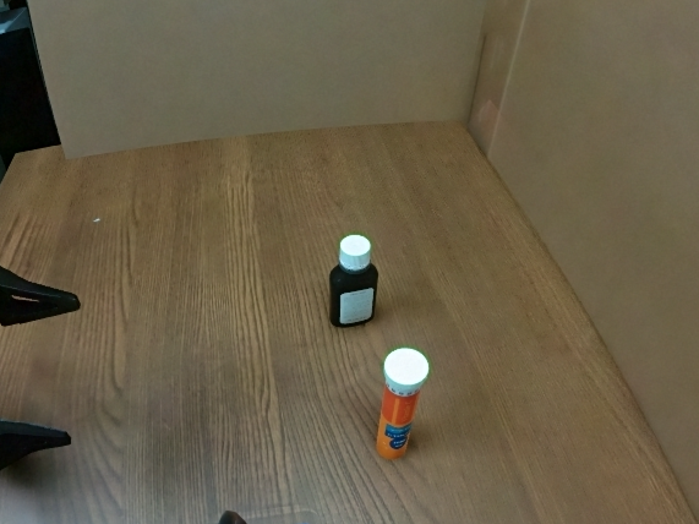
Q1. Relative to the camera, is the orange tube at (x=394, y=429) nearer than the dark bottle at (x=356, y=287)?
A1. yes

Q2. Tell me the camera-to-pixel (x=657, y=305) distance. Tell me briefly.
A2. Estimated at 48.7 centimetres.

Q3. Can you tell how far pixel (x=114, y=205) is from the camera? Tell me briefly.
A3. I'd estimate 72.9 centimetres.

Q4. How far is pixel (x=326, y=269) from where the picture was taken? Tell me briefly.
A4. Close to 64.9 centimetres.

